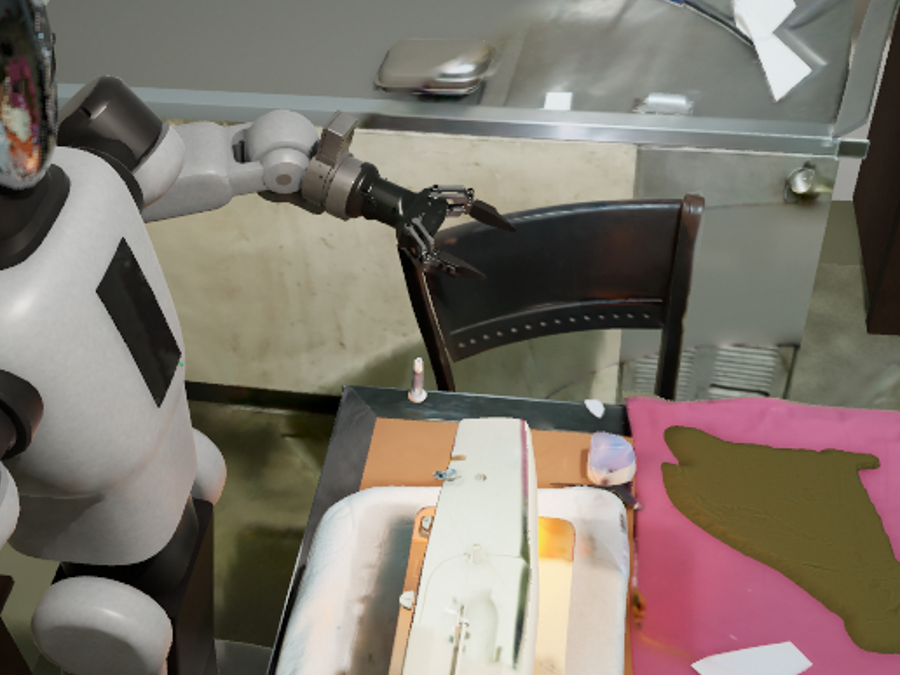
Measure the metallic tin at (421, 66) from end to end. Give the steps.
Actual size ≈ 19.2 cm
Opposite edges: (380, 66), (490, 66)
Size in pixels = 490 - 380 = 110 px
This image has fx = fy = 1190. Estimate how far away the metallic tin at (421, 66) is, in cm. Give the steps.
Distance = focal length * actual size / size in pixels = 1190 * 19.2 / 110 = 207.7 cm
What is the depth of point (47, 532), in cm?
114.9
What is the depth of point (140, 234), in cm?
107.0
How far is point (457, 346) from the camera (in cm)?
172.0
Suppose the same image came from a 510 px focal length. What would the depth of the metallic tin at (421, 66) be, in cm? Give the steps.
Distance = focal length * actual size / size in pixels = 510 * 19.2 / 110 = 89.0 cm
